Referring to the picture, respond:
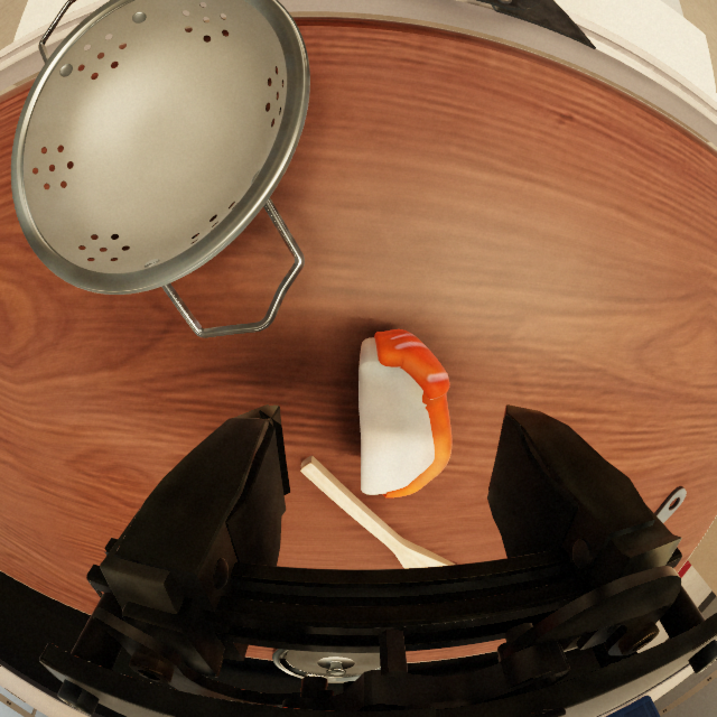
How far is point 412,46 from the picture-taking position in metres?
0.092

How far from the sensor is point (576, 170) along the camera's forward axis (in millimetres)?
108

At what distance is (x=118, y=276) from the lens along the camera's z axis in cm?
7.7

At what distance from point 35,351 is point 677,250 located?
31.0 cm

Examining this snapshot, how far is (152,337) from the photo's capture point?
4.88 inches

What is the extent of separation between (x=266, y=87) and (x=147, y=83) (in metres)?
0.047

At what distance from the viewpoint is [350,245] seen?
0.383ft

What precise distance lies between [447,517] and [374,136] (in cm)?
16.4

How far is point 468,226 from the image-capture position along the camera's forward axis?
11.5 centimetres

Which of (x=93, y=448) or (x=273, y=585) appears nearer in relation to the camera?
(x=273, y=585)

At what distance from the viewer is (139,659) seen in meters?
0.029

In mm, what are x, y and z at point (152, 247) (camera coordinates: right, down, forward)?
(-61, -33, 91)

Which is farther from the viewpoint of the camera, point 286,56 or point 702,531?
point 702,531

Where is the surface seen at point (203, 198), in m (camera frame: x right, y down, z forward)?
(-0.047, -0.049, 0.095)

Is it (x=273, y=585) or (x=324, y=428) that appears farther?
(x=324, y=428)

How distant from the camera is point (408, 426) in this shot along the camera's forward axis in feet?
0.354

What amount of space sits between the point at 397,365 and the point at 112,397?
0.123m
